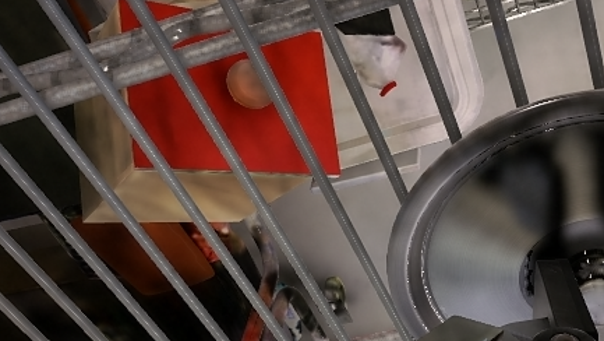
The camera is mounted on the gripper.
**Which is further off, the point at (363, 137) or the point at (343, 31)?**
the point at (363, 137)

**Which is further off, the point at (473, 329) or the point at (177, 313)?**
the point at (177, 313)

**Which is further off, the point at (59, 182) or the point at (495, 248)?**
the point at (59, 182)

**How far apart, point to point, are the point at (495, 248) and the point at (59, 182)?**
22.6 in

